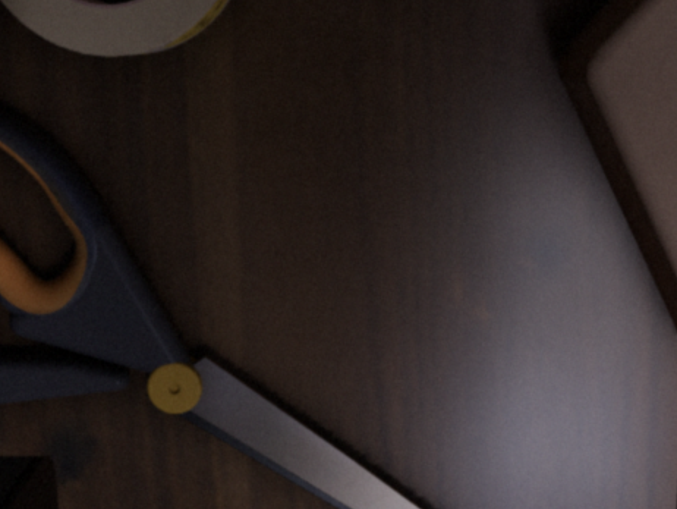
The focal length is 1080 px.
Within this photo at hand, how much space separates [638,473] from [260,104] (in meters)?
0.151

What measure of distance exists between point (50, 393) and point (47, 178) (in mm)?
60

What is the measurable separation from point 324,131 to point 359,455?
94mm

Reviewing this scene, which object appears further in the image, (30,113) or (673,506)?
(673,506)

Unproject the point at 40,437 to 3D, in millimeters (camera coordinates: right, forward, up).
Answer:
(-86, 310, -53)

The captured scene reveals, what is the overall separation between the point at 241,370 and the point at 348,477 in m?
0.043

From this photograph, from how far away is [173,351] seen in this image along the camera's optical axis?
295 millimetres

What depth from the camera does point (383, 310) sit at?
302 millimetres

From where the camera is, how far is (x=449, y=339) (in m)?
0.303

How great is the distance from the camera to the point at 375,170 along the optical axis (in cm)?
29.4

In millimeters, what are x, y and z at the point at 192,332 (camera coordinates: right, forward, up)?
(-41, 303, -22)

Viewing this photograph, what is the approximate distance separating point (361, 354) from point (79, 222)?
0.280 ft

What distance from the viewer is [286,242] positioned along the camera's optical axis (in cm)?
29.8

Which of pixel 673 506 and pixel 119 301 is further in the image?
pixel 673 506

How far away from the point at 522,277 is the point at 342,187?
0.184 feet

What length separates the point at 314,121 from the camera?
0.956ft

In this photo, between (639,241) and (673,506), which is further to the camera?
(673,506)

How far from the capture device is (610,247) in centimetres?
29.8

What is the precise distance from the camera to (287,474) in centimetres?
30.6

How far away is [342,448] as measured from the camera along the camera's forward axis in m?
0.310

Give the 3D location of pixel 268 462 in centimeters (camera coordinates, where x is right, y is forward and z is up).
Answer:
(-2.0, 30.6, -5.9)
